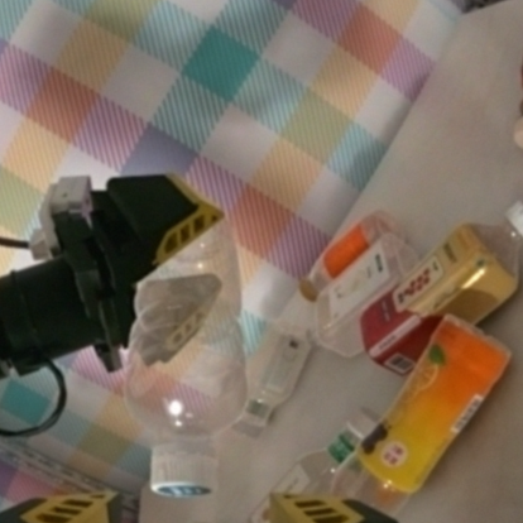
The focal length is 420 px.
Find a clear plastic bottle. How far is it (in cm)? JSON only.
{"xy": [190, 317], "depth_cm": 19.8}
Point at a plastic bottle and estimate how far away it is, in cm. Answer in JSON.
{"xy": [455, 354], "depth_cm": 24.2}
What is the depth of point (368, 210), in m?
0.591
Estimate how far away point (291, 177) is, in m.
0.634
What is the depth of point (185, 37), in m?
0.587
